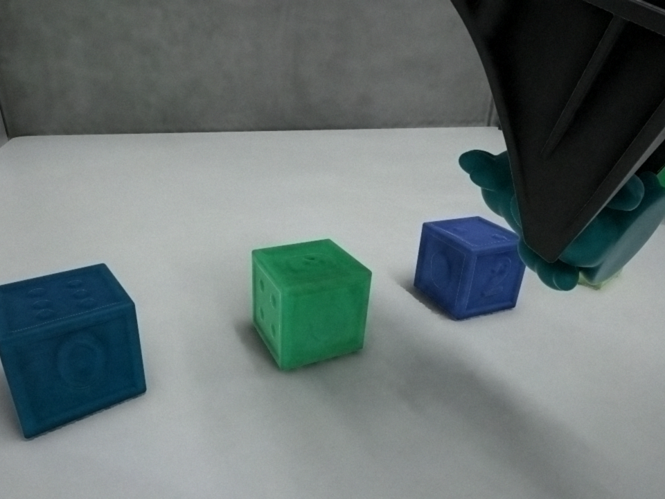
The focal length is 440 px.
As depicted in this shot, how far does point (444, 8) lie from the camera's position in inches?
43.04

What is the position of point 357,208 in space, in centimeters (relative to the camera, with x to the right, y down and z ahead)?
(2.9, -4.9, 52.3)

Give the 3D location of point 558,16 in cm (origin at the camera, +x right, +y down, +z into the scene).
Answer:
(6.8, -7.0, 13.4)

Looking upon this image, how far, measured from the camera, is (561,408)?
9.12 inches

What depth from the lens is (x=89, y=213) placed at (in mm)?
460

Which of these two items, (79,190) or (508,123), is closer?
(508,123)

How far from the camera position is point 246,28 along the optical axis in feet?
3.043

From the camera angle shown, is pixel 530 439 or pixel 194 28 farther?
pixel 194 28

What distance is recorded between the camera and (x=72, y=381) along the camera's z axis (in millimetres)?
194

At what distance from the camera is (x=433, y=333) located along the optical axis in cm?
28.9

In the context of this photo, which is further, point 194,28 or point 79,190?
point 194,28

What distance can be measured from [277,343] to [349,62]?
949mm

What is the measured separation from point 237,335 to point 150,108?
79.9 centimetres

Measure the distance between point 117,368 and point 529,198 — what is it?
19.6 cm

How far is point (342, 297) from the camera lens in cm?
24.2

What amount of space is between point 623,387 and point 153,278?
1.041 ft

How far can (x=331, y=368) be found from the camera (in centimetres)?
24.9
